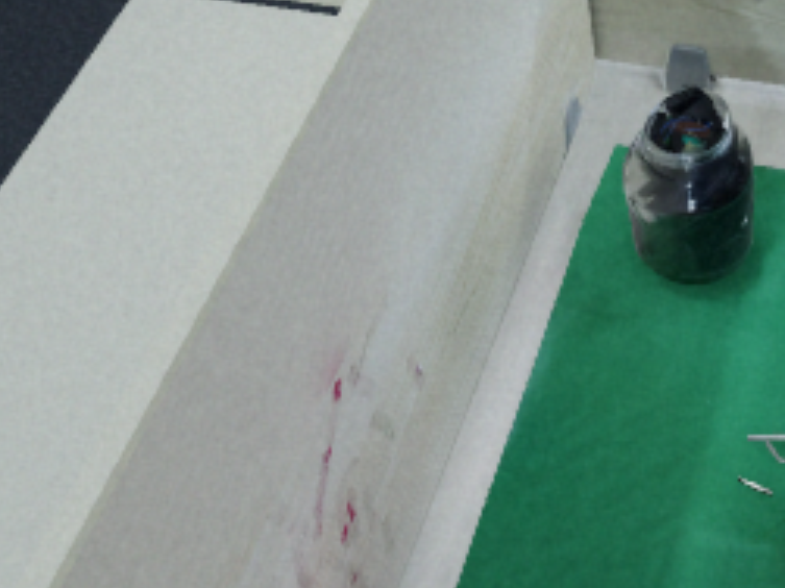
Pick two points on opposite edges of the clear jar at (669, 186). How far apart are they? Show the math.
Actual span ≈ 10.8 cm
Endpoints: (622, 186), (752, 186)
Apparent span = 752 − 622 = 130 px
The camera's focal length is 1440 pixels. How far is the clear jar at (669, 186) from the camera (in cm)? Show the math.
Depth = focal length × actual span ÷ apparent span = 1440 × 10.8 ÷ 130 = 119.6 cm
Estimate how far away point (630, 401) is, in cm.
119.5
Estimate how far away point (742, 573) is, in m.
1.080
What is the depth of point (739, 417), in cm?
116.8
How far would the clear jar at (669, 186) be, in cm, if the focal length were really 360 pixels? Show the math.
Depth = focal length × actual span ÷ apparent span = 360 × 10.8 ÷ 130 = 29.9 cm
